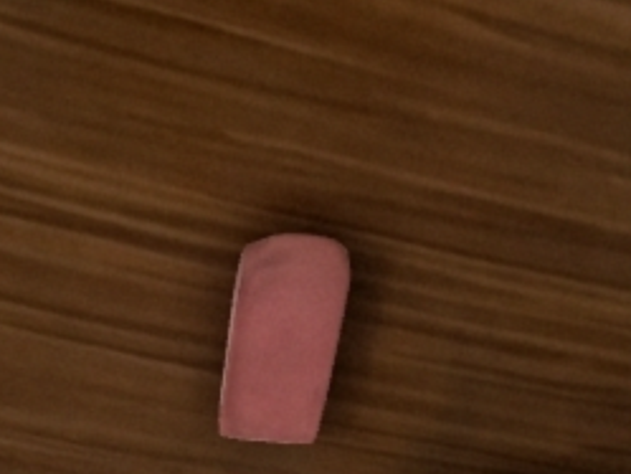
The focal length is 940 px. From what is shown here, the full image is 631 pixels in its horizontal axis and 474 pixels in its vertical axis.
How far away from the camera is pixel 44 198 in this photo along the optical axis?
0.171 m

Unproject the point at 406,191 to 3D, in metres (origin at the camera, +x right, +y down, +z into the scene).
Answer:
(0.017, -0.008, 0.175)

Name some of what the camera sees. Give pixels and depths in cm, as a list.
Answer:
- pink eraser [280, 404]: 18.9 cm

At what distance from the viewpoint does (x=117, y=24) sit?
153mm

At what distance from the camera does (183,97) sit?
16.1 centimetres

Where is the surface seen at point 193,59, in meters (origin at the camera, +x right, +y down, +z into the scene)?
(-0.021, -0.030, 0.158)

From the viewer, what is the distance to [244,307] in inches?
6.88

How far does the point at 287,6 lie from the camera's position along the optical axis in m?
0.154

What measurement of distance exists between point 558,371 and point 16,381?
0.379ft

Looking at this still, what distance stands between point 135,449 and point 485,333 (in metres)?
0.082

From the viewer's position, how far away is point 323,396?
7.42 inches

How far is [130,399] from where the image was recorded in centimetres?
20.1

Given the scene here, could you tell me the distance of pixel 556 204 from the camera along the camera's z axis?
0.179 m

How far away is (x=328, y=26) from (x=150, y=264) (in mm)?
58
